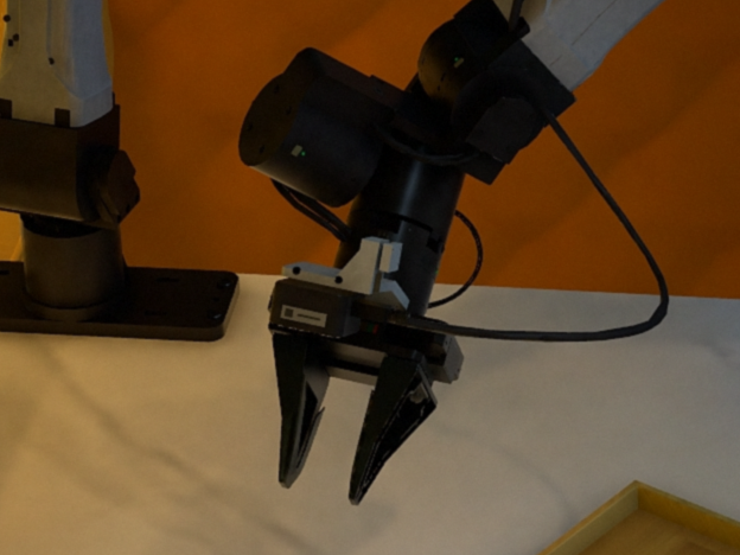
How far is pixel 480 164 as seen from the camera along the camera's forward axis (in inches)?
87.31

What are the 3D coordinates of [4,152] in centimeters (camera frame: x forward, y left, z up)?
(244.7, 22.2, 7.6)

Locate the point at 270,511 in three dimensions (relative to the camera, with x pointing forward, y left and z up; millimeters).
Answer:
(2341, 58, -136)

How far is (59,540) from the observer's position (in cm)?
232.4

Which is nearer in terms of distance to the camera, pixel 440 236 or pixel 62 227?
pixel 440 236

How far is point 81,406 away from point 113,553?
0.526ft

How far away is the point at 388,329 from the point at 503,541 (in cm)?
17.2

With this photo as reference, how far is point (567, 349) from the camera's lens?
97.68 inches

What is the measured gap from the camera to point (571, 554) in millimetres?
2277

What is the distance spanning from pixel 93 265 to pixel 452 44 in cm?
36.6

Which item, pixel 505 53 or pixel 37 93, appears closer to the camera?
pixel 505 53

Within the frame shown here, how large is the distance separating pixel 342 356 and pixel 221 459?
178mm

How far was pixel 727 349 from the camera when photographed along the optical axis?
2474 mm

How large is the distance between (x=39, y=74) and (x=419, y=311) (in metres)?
0.33

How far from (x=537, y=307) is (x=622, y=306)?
0.05 m

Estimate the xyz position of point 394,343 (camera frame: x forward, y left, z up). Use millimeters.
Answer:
(2241, -14, -37)

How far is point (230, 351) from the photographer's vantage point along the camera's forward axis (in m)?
2.49

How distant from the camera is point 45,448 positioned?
240.8 centimetres

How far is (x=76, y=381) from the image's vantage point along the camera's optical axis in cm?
247.1

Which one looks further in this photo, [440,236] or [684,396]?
[684,396]

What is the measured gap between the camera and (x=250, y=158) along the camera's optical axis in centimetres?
221.3
